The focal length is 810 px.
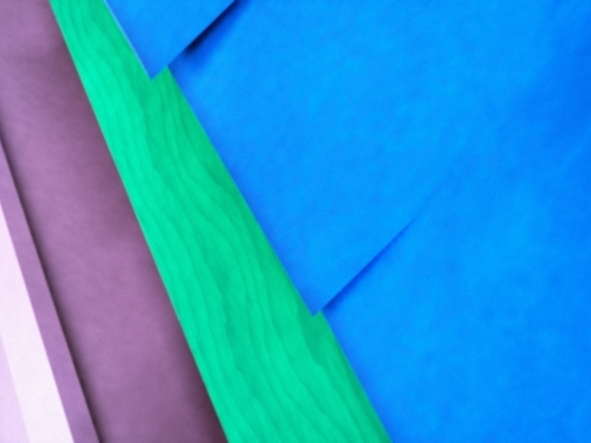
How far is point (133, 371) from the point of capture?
278 millimetres

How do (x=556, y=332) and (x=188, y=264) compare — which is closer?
(x=556, y=332)

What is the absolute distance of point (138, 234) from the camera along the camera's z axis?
0.334 metres

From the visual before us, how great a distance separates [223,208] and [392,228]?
60 mm

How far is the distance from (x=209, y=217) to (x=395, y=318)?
0.069 metres

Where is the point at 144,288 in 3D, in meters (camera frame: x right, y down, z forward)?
(-0.058, 0.026, 0.312)

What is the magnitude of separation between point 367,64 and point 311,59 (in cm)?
1.4

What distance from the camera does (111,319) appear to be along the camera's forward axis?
0.290m

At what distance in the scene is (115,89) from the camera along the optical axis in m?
0.240

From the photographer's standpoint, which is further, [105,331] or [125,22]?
[105,331]

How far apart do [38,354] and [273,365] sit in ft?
0.331

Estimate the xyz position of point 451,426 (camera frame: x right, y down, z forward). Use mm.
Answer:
(26, 35, 136)

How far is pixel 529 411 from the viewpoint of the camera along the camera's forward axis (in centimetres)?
12.7

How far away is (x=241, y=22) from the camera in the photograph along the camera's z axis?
178 mm

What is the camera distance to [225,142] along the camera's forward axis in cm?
17.7

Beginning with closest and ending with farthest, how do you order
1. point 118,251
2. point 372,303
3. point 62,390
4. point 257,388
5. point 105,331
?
point 372,303
point 257,388
point 62,390
point 105,331
point 118,251

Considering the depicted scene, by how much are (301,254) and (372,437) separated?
38mm

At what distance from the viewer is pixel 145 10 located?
186mm

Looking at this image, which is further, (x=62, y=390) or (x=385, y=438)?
(x=62, y=390)

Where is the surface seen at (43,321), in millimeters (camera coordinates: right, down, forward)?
(-78, 31, 252)

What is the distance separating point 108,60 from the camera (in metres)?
0.245

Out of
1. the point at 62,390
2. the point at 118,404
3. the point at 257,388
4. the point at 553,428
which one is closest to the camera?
the point at 553,428
